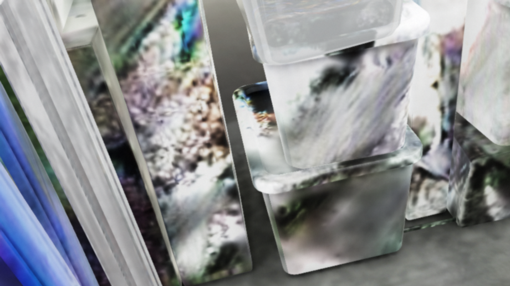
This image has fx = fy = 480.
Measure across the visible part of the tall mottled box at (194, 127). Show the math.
True span ≈ 15.0 cm
Edges: (139, 145), (224, 118)
Span in the image = √((224 − 139)² + (145 − 118)²) = 89 px
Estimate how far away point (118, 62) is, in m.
0.72
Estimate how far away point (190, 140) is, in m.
0.83
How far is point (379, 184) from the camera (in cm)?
90.1
